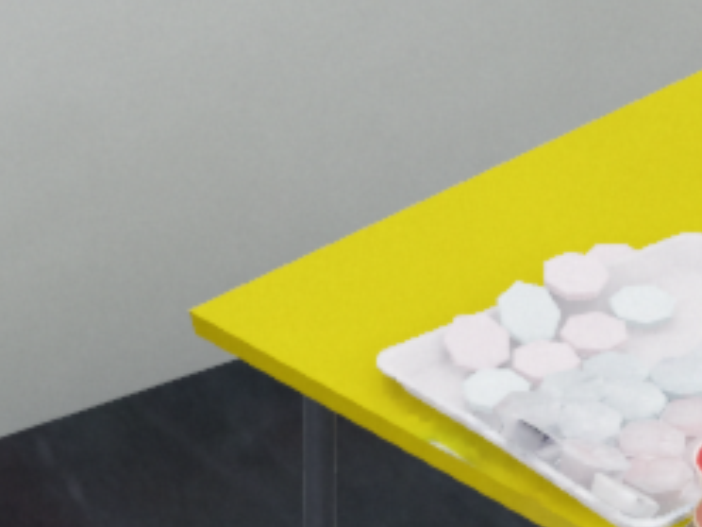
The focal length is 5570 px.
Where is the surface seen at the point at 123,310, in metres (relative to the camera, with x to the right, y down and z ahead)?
(-0.221, 0.045, 5.425)

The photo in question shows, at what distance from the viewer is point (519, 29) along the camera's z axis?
5.521 m

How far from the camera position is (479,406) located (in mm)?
3834

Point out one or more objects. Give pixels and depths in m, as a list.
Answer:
- pale pink octagonal block (474,352): 3.877 m

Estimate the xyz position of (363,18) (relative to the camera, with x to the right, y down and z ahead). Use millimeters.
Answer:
(12, -238, 5405)

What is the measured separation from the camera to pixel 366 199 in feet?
18.123

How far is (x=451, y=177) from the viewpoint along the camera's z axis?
5.570 m

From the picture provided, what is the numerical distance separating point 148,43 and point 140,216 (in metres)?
0.192

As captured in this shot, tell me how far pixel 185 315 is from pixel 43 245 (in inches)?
8.04

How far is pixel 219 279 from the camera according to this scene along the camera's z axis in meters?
5.472

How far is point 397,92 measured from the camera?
5.475 metres

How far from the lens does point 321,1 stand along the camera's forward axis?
5365mm

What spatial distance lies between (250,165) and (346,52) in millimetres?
145

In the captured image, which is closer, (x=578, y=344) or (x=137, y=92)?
(x=578, y=344)

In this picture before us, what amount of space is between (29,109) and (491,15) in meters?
0.516

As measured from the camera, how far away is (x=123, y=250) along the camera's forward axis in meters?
5.388
